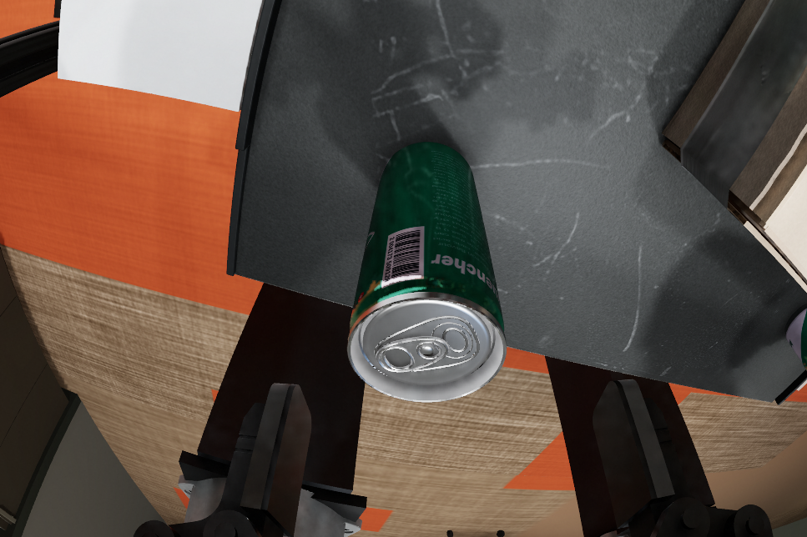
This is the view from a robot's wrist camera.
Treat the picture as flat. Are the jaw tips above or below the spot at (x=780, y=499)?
Above
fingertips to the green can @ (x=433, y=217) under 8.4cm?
Yep
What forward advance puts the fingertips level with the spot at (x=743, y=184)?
6.9cm
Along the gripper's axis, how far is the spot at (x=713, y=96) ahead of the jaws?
12.5cm
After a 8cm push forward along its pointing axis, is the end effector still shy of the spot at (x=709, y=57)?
Yep
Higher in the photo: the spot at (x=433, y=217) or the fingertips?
The spot at (x=433, y=217)
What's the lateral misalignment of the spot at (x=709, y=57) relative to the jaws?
Right: 15.4cm
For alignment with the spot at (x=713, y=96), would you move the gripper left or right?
Right
